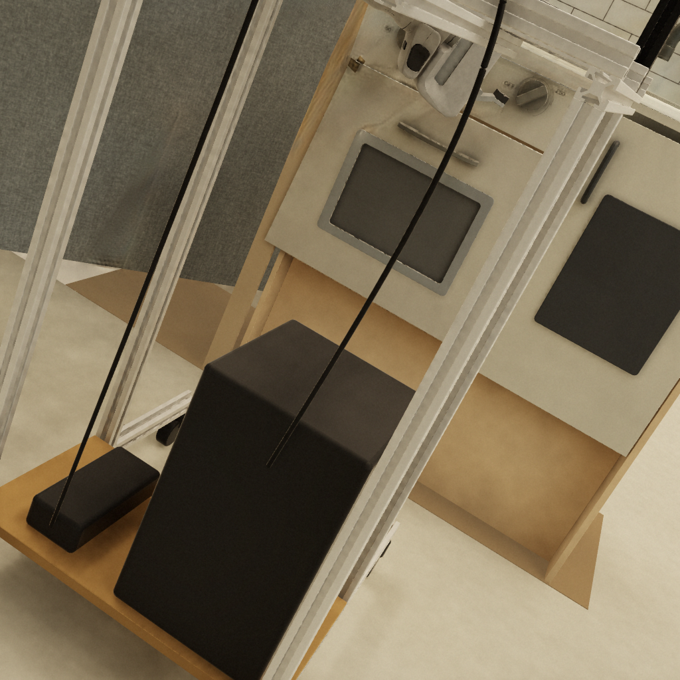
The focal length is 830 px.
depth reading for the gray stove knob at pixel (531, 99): 1.087 m
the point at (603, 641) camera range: 1.189 m
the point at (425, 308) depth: 1.225 m
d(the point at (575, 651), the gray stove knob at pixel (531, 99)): 0.751 m
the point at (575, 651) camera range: 1.141 m
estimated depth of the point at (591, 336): 1.148 m
